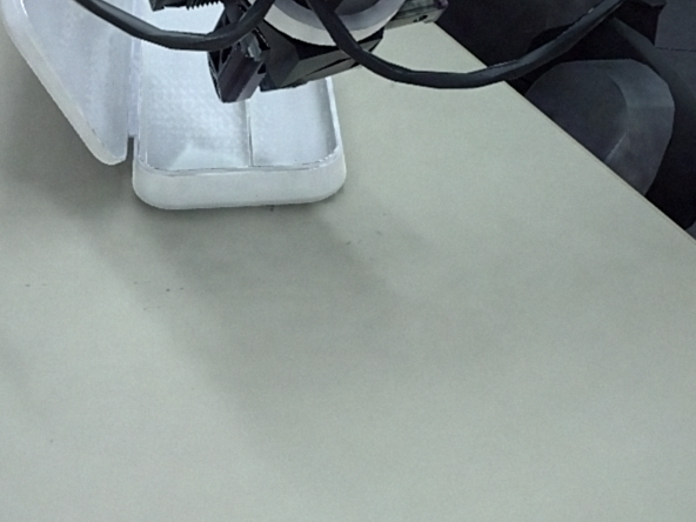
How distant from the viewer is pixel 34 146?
62.3cm

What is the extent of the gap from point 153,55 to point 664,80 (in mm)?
298

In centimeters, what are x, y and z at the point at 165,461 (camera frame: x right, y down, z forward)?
(-6.2, 6.7, 47.5)

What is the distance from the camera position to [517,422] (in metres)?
0.491

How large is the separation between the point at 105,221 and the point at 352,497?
181 mm

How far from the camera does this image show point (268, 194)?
22.96 inches

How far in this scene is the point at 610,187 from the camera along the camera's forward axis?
23.65 inches

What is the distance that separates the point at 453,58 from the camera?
0.685 metres

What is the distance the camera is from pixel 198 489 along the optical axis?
46.5 cm

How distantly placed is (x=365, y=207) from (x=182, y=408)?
0.136m

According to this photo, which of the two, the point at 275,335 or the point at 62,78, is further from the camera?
the point at 62,78

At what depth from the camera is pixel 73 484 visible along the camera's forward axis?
1.530 ft

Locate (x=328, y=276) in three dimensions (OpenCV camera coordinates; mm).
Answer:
(-8, 6, 552)

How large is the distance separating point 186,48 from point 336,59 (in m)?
0.079

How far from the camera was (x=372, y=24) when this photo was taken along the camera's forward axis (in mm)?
478

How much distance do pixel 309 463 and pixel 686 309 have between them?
162 millimetres

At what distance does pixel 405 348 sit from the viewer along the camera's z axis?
1.706 ft

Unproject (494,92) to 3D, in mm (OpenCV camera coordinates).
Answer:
(69, -79, 661)

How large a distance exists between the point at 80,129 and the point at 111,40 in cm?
10.3
